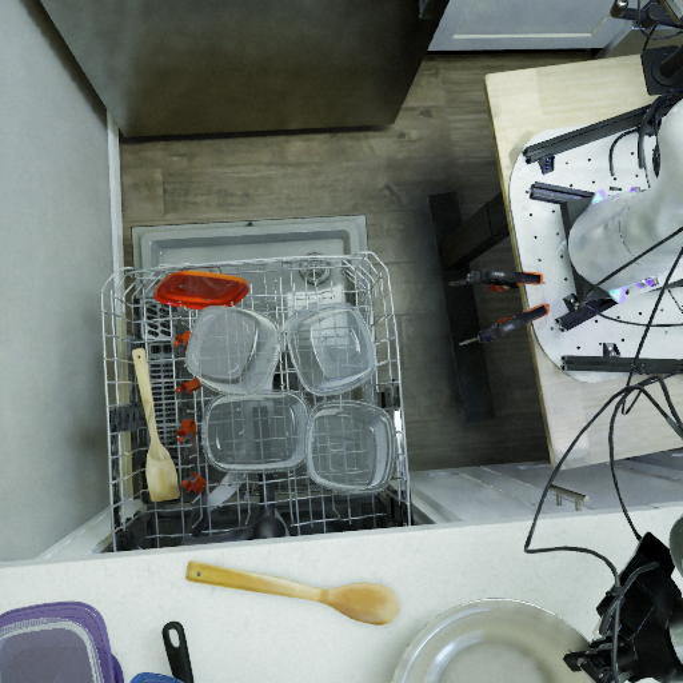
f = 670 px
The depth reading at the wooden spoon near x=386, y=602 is 3.1ft.
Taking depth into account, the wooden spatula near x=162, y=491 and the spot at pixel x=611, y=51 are 5.5ft apart.
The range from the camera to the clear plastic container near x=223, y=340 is 4.1ft.
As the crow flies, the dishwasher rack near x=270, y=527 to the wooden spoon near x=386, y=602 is 1.2ft.
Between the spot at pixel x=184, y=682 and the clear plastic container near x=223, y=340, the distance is 1.9ft.
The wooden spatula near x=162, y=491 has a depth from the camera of 4.3ft.
